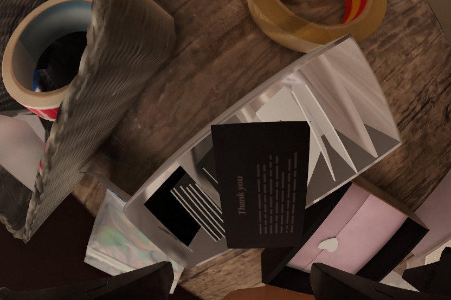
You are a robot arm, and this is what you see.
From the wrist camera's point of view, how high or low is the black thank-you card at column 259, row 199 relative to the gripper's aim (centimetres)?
up: 2.3cm

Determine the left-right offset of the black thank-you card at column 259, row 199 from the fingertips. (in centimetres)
right: 1.1cm

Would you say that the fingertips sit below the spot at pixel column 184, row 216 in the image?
yes

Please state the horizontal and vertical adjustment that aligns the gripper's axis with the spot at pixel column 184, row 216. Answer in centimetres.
left: 5.7cm and down: 1.3cm

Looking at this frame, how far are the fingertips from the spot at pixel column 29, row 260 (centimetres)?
29.3cm

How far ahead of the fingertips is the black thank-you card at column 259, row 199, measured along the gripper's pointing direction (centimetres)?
4.3cm

